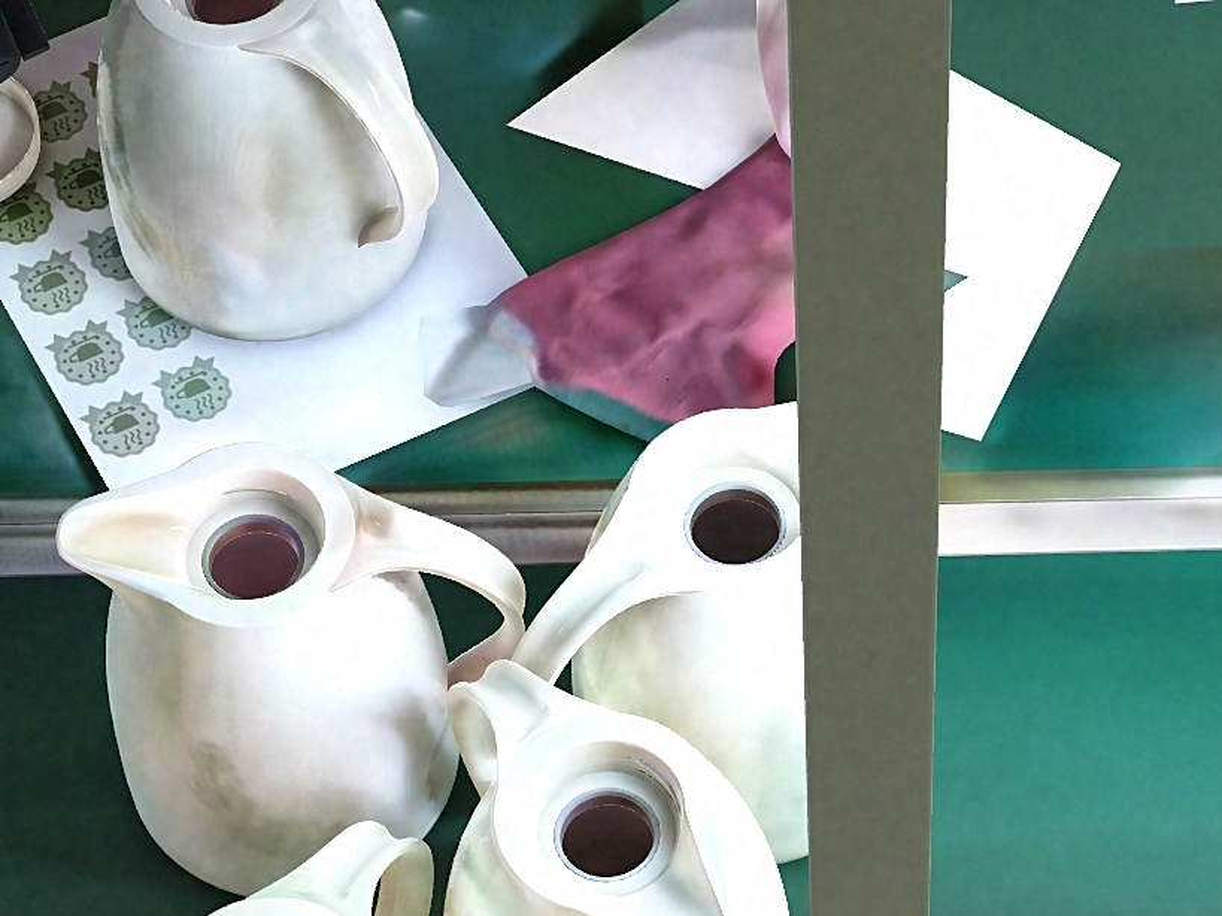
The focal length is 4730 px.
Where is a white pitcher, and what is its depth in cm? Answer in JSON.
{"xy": [272, 646], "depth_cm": 195.5}
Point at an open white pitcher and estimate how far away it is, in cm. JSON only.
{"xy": [273, 169], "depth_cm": 214.2}
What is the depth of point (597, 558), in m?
1.965
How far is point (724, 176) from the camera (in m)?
2.287
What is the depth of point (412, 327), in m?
2.250
